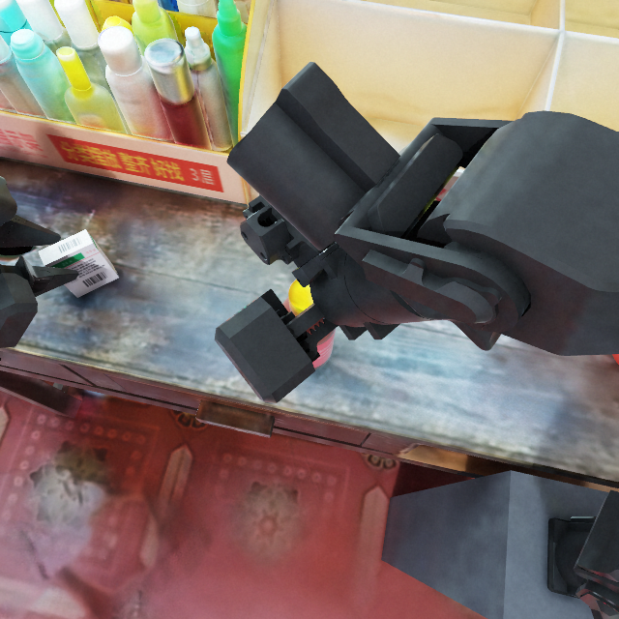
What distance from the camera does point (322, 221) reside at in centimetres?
21.4

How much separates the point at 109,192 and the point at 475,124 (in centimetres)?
54.2

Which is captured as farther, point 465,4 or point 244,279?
point 465,4

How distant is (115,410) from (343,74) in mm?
1040

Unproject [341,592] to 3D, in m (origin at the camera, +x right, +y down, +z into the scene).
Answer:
(0.075, 0.657, 1.121)

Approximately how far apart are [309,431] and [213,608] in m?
0.734

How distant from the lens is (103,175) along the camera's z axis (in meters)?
0.630

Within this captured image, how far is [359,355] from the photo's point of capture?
540 millimetres

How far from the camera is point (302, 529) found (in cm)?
116.7

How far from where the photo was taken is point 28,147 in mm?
610

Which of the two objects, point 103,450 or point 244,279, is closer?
point 244,279

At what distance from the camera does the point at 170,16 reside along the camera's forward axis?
0.521m

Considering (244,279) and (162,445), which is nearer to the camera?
(244,279)

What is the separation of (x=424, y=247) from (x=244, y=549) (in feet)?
3.841

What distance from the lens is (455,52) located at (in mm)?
532

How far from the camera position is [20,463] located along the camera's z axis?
123.1 centimetres

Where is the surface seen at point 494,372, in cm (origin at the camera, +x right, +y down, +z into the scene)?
(20.5, 7.0, 53.4)

